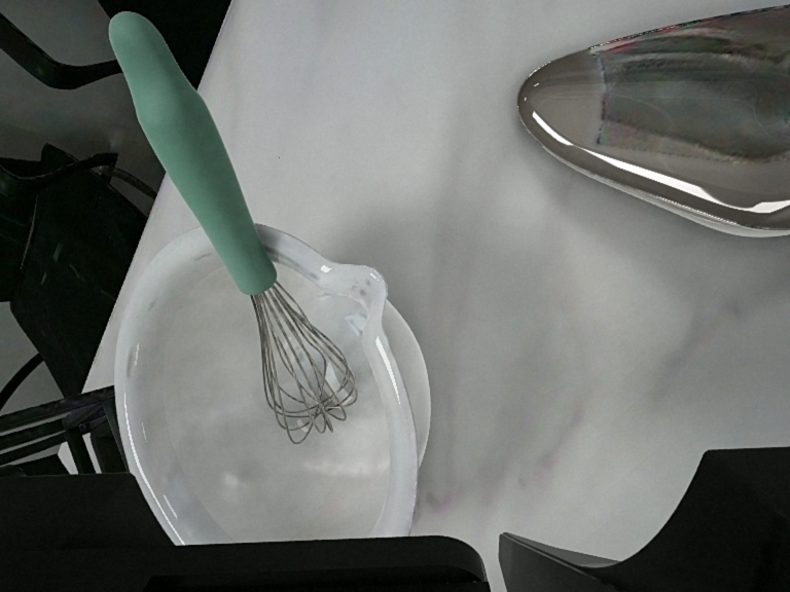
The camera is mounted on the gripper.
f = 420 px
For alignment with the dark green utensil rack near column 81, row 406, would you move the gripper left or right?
left

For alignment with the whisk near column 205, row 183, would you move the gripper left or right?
left

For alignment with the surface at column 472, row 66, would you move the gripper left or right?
right

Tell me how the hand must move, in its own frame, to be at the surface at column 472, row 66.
right 5.0 centimeters; up 18.3 centimeters; forward 21.1 centimeters

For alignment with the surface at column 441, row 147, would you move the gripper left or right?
right

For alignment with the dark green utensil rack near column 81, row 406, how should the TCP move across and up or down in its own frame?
left 26.1 centimeters; down 7.0 centimeters

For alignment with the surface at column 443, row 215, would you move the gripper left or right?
right

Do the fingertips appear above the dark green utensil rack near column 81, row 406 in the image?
no

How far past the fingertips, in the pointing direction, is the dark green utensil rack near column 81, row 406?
19.5 centimeters

